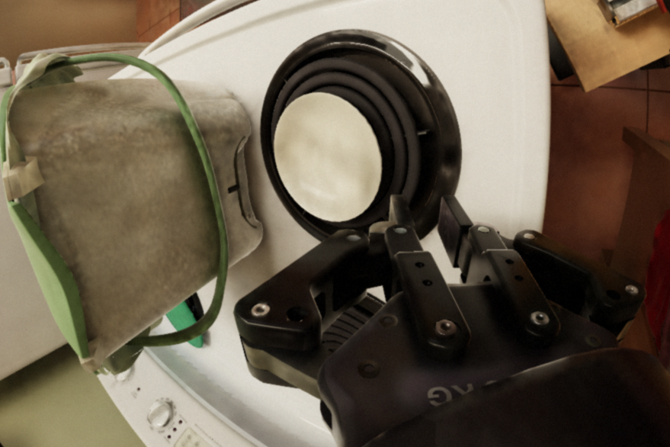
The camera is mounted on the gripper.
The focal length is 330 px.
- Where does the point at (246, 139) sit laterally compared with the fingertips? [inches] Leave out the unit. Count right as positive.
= -5.7
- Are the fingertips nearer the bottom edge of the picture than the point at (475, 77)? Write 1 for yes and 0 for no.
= 1
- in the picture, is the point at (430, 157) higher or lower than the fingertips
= higher
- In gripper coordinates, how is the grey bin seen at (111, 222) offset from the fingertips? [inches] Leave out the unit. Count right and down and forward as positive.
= -8.5, 0.9, 0.7
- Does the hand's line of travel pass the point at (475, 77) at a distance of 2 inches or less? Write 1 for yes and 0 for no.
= 0
